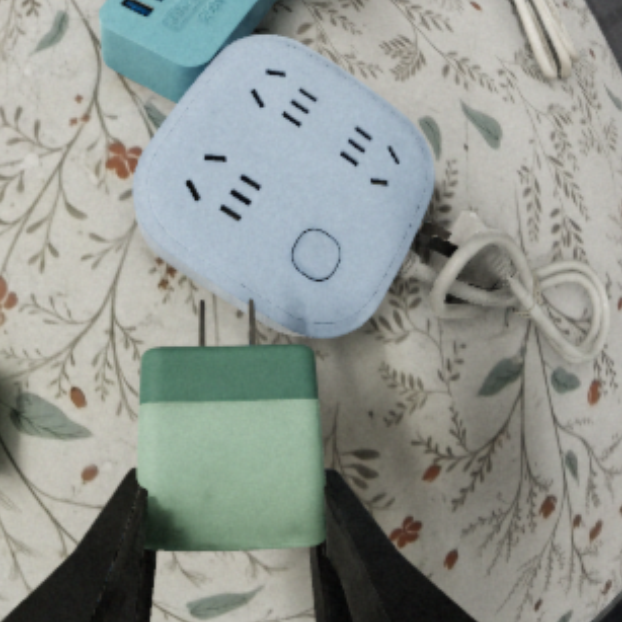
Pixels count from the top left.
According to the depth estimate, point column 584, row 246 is ten inches from the camera.
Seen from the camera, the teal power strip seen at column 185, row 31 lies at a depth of five inches.
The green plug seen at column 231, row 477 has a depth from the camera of three inches.
